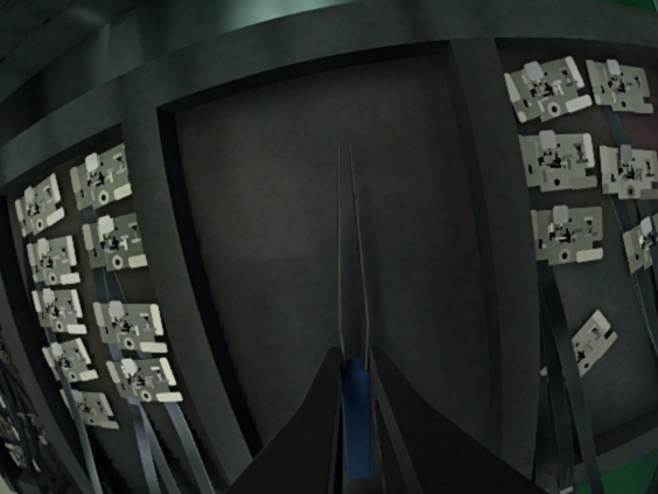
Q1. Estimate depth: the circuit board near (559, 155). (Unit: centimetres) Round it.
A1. 11 cm.

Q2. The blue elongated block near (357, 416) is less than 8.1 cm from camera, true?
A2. No.

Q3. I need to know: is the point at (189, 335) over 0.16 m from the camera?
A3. No.

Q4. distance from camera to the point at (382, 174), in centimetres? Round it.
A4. 12 cm.

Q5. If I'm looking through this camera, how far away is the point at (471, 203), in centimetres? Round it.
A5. 12 cm.

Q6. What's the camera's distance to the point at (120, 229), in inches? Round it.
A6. 5 in.

